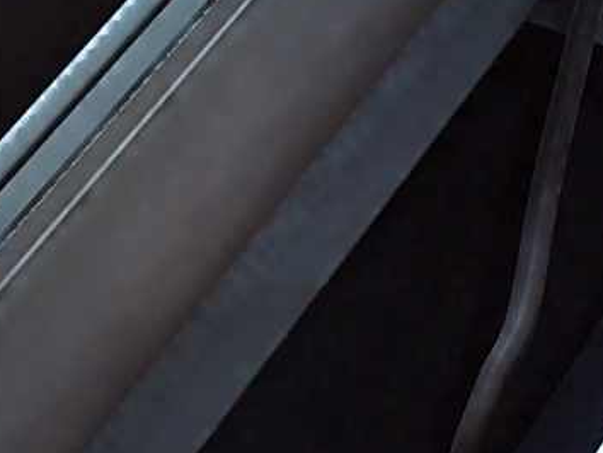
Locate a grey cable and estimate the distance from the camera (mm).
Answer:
[549, 184], 832 mm

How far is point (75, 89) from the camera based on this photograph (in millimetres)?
861

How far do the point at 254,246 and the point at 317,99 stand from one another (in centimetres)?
3.9

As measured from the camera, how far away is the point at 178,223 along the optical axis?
0.793 m

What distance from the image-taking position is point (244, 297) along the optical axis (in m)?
0.812

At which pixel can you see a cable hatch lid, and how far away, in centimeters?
(184, 263), 79.6 centimeters

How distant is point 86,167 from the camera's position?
2.488 ft

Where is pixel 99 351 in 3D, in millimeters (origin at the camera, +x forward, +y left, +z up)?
(769, 39, -24)

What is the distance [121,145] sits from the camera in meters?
0.770

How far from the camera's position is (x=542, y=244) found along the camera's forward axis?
81.6cm

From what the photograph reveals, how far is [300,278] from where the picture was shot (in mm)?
821

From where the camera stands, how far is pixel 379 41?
34.12 inches

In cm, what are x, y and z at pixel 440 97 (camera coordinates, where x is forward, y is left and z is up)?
(87.4, -3.0, 2.8)
